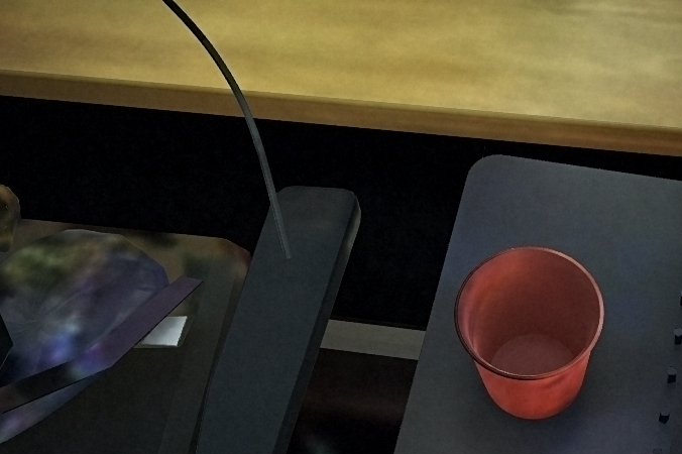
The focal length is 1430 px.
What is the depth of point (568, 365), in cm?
75.1
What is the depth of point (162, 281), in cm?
113.9
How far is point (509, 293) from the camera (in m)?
0.82
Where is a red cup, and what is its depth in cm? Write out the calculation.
Location: (514, 350)
Endpoints: (496, 254), (575, 397)
Size in pixels = √((575 − 496)² + (397 − 254)²) = 163 px
True size ≈ 9.5 cm
Distance from the camera = focal length × true size / size in pixels = 1430 × 9.5 / 163 = 83.3 cm
